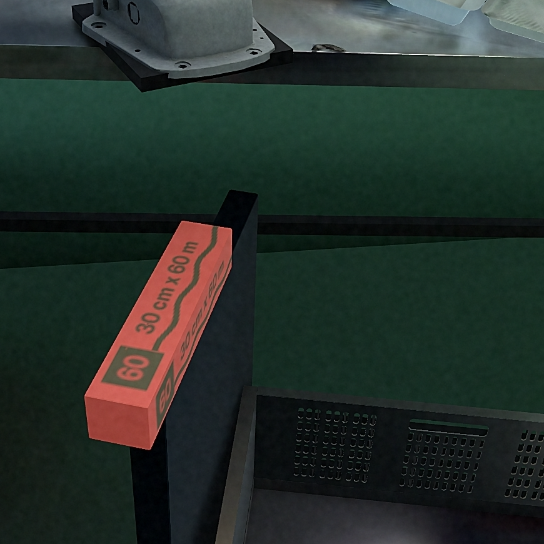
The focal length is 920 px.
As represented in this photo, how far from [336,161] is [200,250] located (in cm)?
149.5

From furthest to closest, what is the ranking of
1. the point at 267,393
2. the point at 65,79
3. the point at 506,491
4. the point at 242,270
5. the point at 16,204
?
the point at 16,204
the point at 506,491
the point at 267,393
the point at 242,270
the point at 65,79

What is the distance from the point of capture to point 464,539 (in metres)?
1.375

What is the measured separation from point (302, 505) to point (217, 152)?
1.263 meters

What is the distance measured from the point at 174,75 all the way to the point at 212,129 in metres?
1.678

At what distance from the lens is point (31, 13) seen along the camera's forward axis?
1.052m

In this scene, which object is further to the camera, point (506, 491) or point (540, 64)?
point (506, 491)

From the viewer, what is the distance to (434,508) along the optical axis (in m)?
1.418

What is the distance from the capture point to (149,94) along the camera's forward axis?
2720 mm

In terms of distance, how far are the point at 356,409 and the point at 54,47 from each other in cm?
64.9

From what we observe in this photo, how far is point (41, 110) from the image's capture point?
2613mm

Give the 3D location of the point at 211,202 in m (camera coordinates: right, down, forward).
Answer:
(-0.150, -0.170, 2.268)

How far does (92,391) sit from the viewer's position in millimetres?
826

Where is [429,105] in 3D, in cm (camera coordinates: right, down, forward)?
(46.9, -49.5, 273.3)

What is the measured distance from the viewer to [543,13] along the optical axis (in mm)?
990

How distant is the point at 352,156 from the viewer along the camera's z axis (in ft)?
8.132

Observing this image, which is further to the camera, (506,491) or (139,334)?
(506,491)
